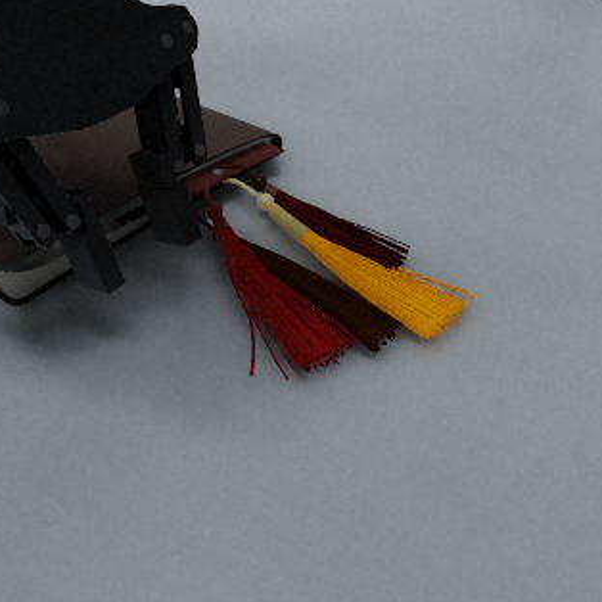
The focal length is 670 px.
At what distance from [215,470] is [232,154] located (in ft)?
0.510

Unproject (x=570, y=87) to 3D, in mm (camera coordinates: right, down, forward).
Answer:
(183, -146, 418)

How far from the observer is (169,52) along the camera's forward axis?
0.663ft

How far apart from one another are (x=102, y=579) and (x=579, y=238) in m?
0.237

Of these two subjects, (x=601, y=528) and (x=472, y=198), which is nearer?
(x=601, y=528)

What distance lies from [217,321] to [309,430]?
5.4 centimetres

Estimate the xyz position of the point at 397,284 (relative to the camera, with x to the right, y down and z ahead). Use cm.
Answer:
(3.4, -0.6, 23.7)

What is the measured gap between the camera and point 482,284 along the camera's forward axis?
0.251 metres

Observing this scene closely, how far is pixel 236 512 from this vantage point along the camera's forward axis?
0.564 ft

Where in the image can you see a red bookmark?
(217, 173)

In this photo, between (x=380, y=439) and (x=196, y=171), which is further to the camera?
(x=196, y=171)

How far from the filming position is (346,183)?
29.8cm

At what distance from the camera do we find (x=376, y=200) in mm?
289

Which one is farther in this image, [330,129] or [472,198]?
[330,129]

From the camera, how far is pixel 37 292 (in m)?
0.231

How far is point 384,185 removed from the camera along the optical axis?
29.9 cm

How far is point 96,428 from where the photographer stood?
0.189 m

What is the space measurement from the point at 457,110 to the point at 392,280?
0.567ft
